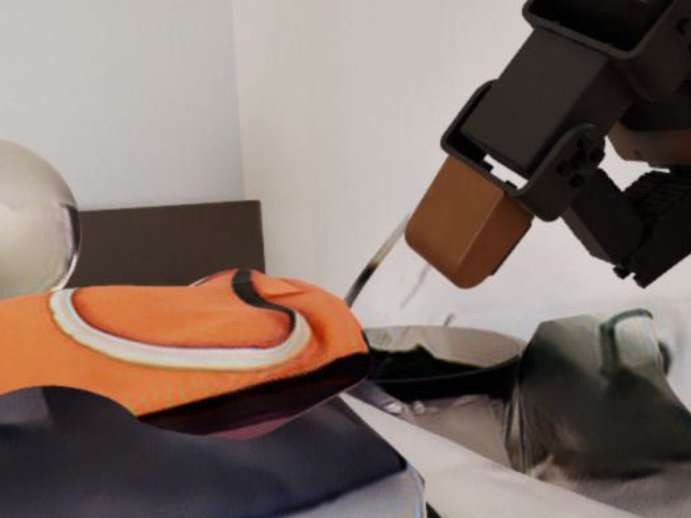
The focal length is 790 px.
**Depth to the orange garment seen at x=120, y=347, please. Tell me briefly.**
Along the camera's viewing axis, the orange garment seen at x=120, y=347 is 13.0 inches out.

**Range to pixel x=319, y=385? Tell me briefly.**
The z-distance from the camera to pixel x=319, y=385 is 12.4 inches.

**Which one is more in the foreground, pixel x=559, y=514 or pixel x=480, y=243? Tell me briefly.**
From the camera's viewpoint, the closer of pixel x=559, y=514 and pixel x=480, y=243 is pixel x=480, y=243.

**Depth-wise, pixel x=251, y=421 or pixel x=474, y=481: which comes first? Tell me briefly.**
In the comparison between pixel x=251, y=421 and pixel x=474, y=481, the closer to the camera is pixel x=251, y=421.

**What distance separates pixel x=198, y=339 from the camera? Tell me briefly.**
Seen from the camera, pixel x=198, y=339 lies at a depth of 12.9 inches.

